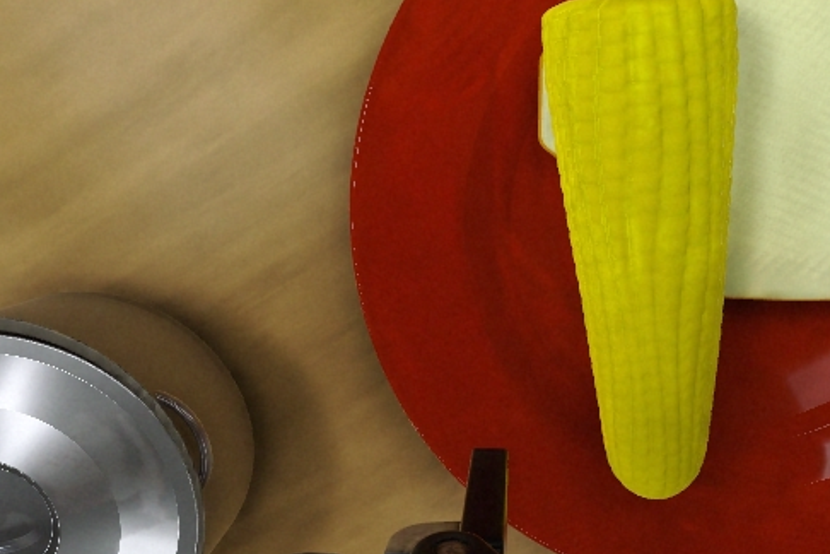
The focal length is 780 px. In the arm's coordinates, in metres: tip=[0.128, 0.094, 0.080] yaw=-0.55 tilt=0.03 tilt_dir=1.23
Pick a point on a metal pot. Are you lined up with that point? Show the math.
Metal pot: pixel (169, 353)
Spot straight below the gripper: (645, 400)
Offset right in the image ≈ -0.149 m
Offset up in the image ≈ 0.000 m
Image right, in the arm's axes = (cos(yaw), sin(yaw)) = (cos(-0.55), sin(-0.55)) = (0.853, -0.523)
Image up, in the arm's axes = (-sin(yaw), cos(yaw)) = (0.523, 0.853)
Move = offset right * image right + offset up * image up = -0.149 * (0.853, -0.523) + 0.000 * (0.523, 0.853) = (-0.127, 0.078) m
Goal = tip + move = (0.128, 0.094) + (-0.127, 0.078) = (0.001, 0.172) m
Distance to move = sqrt((-0.127)^2 + 0.078^2) = 0.149 m
Lined up (within 0.02 m)? 0.149 >= 0.02, so no
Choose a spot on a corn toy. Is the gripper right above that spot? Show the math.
Corn toy: pixel (675, 50)
Spot straight below the gripper: (645, 400)
Offset right in the image ≈ -0.002 m
Offset up in the image ≈ 0.091 m
Image right, in the arm's axes = (cos(yaw), sin(yaw)) = (cos(-0.55), sin(-0.55)) = (0.853, -0.523)
Image up, in the arm's axes = (-sin(yaw), cos(yaw)) = (0.523, 0.853)
Move = offset right * image right + offset up * image up = -0.002 * (0.853, -0.523) + 0.091 * (0.523, 0.853) = (0.046, 0.079) m
Goal = tip + move = (0.128, 0.094) + (0.046, 0.079) = (0.174, 0.173) m
Distance to move = sqrt(0.046^2 + 0.079^2) = 0.091 m
Lined up (within 0.02 m)? 0.091 >= 0.02, so no
